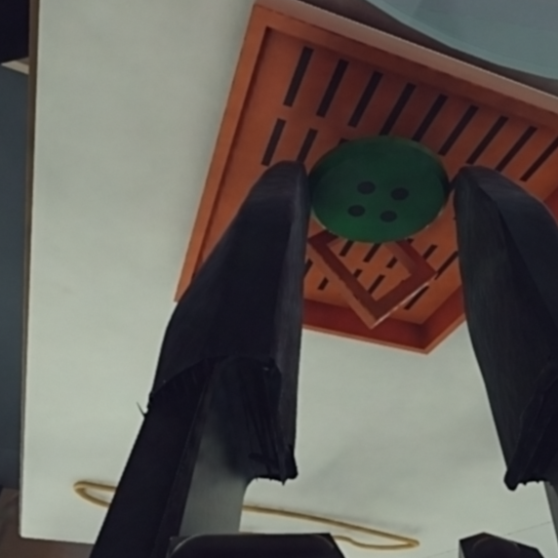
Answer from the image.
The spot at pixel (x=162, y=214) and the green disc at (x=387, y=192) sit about 7.9 centimeters from each other.
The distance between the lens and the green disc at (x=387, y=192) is 9.7 centimeters.
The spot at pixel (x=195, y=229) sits 13.5 centimeters from the camera.
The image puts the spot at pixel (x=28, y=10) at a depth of 26.5 centimeters.
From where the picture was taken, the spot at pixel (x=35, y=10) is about 10.4 centimeters away.
